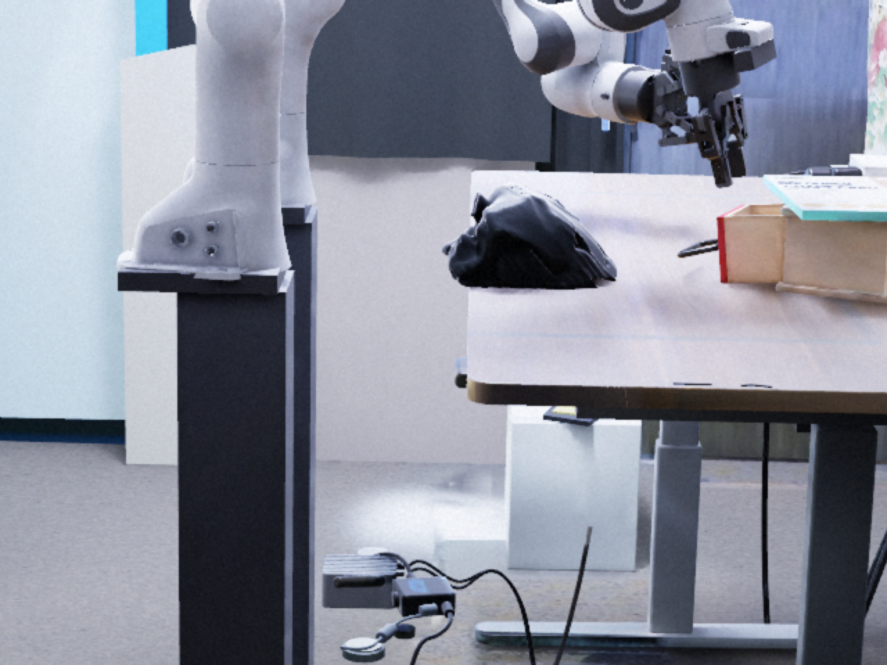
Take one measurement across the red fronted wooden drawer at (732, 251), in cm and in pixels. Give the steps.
Actual span ≈ 10.1 cm
Edge pixels: (732, 209), (732, 284)
Apparent span = 284 − 209 = 75 px
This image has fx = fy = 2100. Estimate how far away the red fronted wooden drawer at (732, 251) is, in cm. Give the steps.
Distance from the camera = focal length × actual span / apparent span = 2100 × 10.1 / 75 = 282.8 cm
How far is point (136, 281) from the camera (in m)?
2.669
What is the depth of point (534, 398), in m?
2.259
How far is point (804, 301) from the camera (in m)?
2.697
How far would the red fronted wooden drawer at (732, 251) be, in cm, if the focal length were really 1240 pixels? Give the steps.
Distance from the camera = focal length × actual span / apparent span = 1240 × 10.1 / 75 = 167.0 cm
